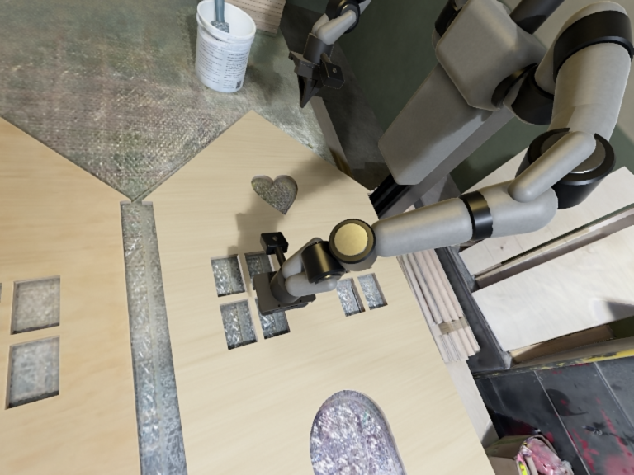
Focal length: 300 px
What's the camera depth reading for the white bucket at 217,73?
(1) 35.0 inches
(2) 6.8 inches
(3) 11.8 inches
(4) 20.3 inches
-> (1)
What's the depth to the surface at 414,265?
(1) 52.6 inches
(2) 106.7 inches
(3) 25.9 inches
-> (1)
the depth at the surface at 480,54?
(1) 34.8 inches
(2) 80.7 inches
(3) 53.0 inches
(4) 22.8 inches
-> (4)
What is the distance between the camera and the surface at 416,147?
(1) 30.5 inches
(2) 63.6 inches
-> (1)
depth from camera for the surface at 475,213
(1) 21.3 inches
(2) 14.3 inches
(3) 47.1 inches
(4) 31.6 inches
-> (2)
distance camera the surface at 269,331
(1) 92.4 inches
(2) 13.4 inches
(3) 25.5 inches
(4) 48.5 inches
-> (3)
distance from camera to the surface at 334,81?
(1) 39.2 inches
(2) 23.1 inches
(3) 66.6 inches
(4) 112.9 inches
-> (2)
